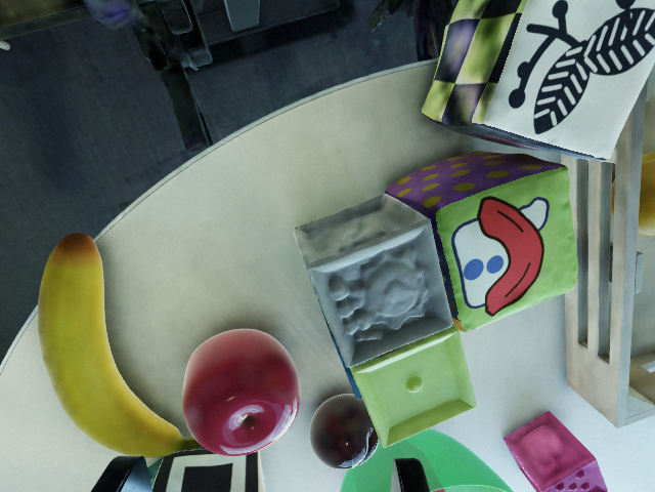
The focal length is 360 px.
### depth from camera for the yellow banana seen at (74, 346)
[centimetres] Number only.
21.1

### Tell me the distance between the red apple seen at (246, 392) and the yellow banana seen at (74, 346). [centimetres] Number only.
10.6

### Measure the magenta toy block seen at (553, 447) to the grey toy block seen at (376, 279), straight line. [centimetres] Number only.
31.2

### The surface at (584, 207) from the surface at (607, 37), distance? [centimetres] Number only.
14.4

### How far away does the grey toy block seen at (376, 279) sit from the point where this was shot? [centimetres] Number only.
15.1

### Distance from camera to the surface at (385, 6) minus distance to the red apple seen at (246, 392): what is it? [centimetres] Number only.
21.5

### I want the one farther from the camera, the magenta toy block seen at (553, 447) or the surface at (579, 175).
magenta toy block seen at (553, 447)

